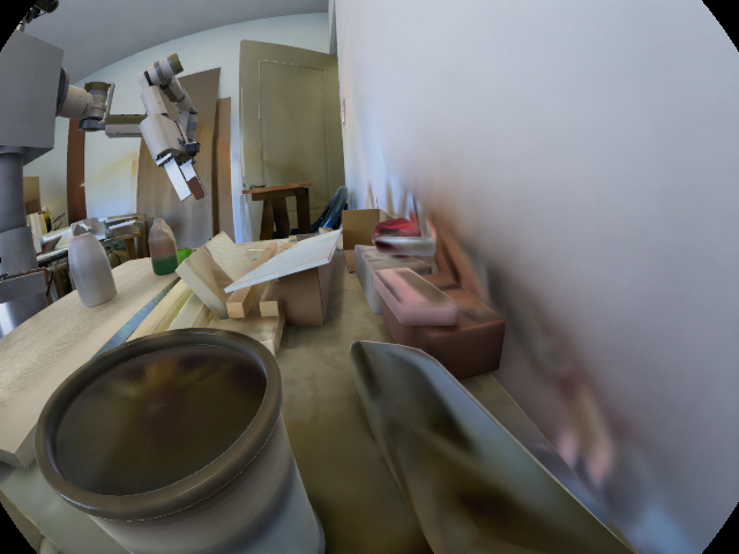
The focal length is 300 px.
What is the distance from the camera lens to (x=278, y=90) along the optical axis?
1701 mm

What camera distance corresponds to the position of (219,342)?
93mm

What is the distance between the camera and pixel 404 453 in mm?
104

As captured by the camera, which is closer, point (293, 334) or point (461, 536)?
point (461, 536)

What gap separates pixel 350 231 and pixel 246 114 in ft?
5.072

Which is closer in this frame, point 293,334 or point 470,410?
point 470,410

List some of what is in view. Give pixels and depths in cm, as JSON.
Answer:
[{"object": "grey container", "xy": [86, 259], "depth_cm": 28.9}, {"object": "pink block", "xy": [417, 305], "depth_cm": 19.3}, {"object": "wooden stool", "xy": [274, 193], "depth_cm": 98.1}, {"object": "tin", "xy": [213, 449], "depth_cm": 5.1}]

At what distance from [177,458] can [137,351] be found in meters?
0.058

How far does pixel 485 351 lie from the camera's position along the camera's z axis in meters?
0.196

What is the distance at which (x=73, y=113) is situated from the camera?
0.437 meters

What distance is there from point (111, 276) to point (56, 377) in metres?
0.242

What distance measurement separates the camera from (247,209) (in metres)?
1.763

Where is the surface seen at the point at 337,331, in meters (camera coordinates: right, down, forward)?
(-0.031, 0.054, 0.287)

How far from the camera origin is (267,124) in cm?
171.5

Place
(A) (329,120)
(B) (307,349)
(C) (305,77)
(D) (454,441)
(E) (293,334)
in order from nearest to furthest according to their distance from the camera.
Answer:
(D) (454,441) → (B) (307,349) → (E) (293,334) → (C) (305,77) → (A) (329,120)

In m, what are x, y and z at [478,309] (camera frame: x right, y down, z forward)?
(0.082, 0.025, 0.213)

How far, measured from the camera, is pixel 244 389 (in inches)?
2.88

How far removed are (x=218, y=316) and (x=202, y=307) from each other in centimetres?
2.1
